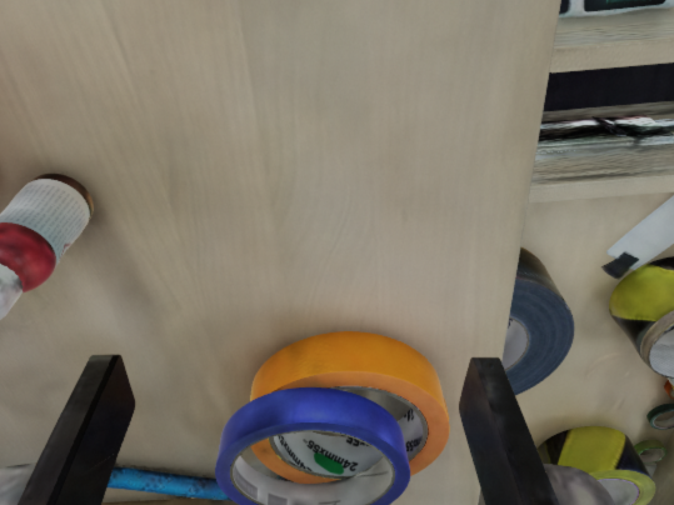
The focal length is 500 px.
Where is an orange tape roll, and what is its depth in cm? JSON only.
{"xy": [402, 370], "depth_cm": 23.8}
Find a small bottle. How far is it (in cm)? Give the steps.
Position in the image: (28, 236)
Edges: (5, 209), (65, 252)
Size in pixels = sqrt((65 - 5)^2 + (252 - 209)^2) = 74 px
Real size ≈ 2.5 cm
Distance = focal length * real size / size in pixels = 500 * 2.5 / 74 = 16.9 cm
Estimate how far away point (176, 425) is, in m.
0.29
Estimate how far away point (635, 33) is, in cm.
25.7
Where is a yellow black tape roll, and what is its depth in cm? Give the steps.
Position in the image: (662, 314)
Edges: (662, 258), (662, 375)
Size in pixels = 375 - 258 = 117 px
Real size ≈ 9.7 cm
Distance = focal length * real size / size in pixels = 500 * 9.7 / 117 = 41.5 cm
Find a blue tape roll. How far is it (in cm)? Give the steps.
Position in the image: (233, 479)
Edges: (218, 446), (405, 446)
Size in pixels = 405 - 218 = 187 px
Real size ≈ 8.8 cm
Distance = focal length * real size / size in pixels = 500 * 8.8 / 187 = 23.5 cm
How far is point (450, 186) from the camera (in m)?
0.20
